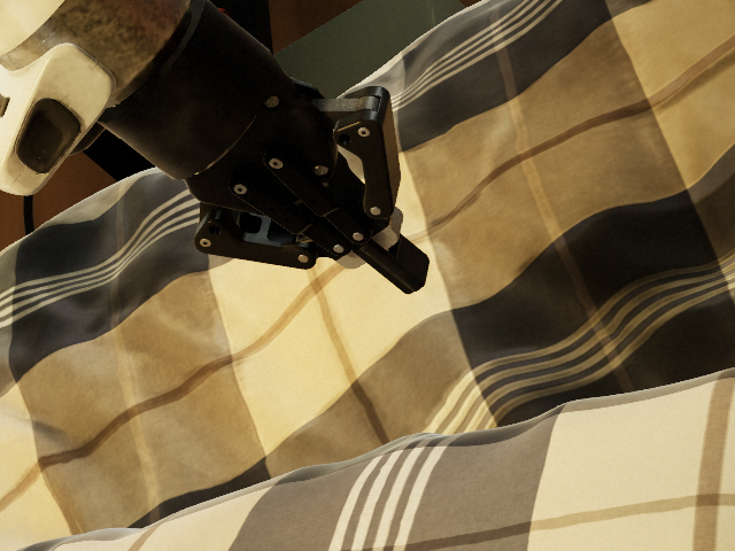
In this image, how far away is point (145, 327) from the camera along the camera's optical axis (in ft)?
4.882

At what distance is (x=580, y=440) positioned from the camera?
105.2 centimetres

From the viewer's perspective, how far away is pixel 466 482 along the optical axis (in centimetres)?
106.9

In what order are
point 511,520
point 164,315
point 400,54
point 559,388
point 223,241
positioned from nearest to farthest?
point 511,520 → point 223,241 → point 559,388 → point 164,315 → point 400,54

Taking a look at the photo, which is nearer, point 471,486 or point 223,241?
point 471,486

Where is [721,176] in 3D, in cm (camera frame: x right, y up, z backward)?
(18.8, 5.3, -128.8)

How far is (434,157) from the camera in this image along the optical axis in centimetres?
142.7

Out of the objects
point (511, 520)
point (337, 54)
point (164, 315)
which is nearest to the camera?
point (511, 520)

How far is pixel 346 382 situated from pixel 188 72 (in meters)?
0.343

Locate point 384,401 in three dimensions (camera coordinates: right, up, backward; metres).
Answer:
(0.009, -0.069, -1.342)

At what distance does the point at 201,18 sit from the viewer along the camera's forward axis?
1.072 m

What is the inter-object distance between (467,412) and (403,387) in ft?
0.202

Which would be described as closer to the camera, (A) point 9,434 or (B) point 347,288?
(B) point 347,288

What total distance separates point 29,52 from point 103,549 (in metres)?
0.281

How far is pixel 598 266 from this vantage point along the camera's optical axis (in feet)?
4.211

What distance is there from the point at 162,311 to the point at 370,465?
39.5 cm

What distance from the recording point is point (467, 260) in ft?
4.455

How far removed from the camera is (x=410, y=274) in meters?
1.149

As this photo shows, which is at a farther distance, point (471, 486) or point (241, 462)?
point (241, 462)

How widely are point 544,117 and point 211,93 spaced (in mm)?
359

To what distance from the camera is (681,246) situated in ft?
4.186

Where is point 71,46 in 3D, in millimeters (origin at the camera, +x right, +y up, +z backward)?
(-126, 98, -1039)

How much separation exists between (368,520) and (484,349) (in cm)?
23.9
